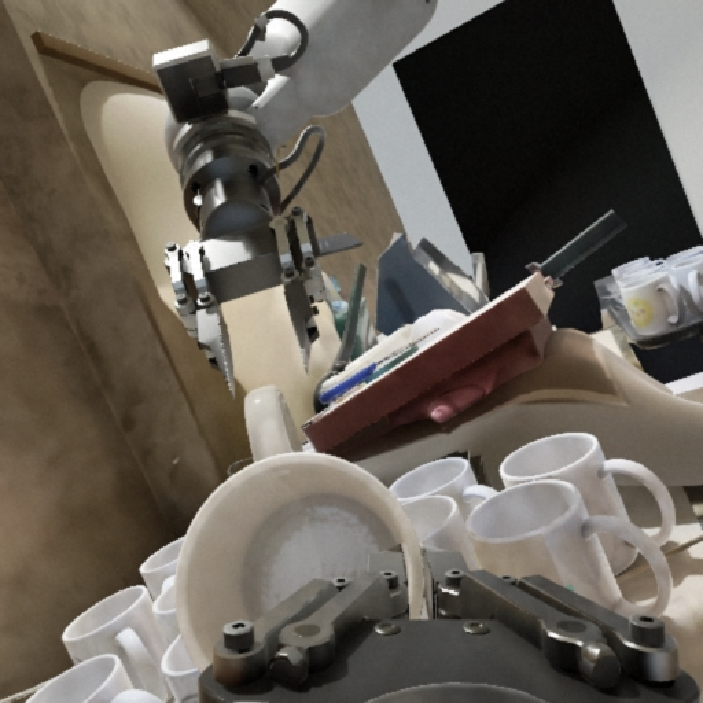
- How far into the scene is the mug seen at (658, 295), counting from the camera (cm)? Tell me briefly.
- Approximately 104.0cm.
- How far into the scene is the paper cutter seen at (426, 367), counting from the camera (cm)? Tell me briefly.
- Approximately 66.6cm.
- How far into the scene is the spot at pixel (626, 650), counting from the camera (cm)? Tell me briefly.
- Approximately 10.6cm.
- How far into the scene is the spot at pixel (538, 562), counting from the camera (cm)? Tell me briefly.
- Approximately 37.5cm.
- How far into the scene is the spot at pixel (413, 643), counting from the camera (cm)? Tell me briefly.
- Approximately 12.2cm.
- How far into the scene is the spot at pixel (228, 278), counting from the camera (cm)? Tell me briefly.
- Approximately 33.7cm.
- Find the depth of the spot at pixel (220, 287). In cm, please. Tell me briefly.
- Somewhere near 33.9cm.
